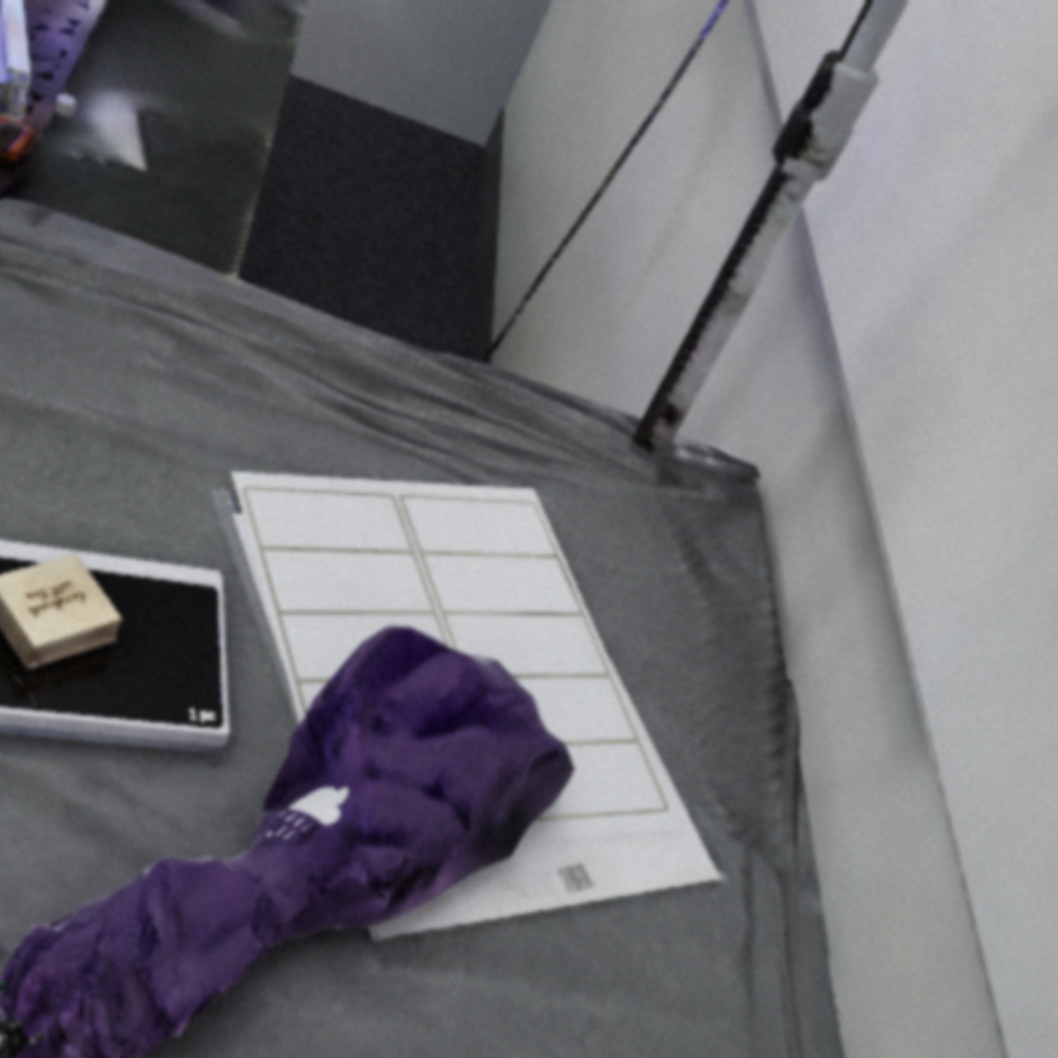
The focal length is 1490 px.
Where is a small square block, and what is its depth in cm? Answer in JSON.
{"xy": [64, 601], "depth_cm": 76.6}
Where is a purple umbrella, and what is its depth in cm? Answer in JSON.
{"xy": [343, 838], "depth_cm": 71.4}
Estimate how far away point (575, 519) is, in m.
1.042
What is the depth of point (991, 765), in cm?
76.2
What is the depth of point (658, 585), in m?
1.028
